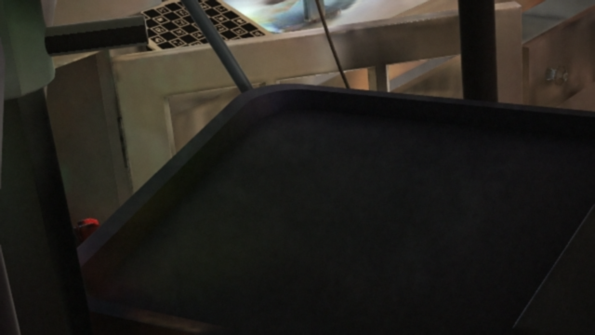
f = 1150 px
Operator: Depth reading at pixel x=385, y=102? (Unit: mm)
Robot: 831 millimeters
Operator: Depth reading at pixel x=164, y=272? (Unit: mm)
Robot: 649 millimeters
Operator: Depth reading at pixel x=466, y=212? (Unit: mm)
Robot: 682 millimeters
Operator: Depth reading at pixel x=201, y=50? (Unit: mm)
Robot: 1350 millimeters
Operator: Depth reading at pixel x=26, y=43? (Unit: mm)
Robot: 369 millimeters
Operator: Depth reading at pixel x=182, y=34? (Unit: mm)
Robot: 1613 millimeters
